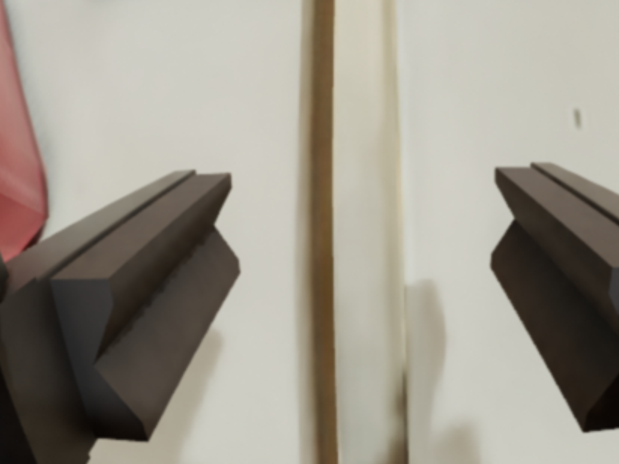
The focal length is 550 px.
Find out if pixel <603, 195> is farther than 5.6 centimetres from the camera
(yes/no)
Yes
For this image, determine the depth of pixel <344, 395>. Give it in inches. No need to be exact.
4
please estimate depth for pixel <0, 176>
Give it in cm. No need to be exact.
14
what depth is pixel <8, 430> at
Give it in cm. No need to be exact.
5
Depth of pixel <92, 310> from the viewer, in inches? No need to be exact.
2
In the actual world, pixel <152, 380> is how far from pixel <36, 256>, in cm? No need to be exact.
2
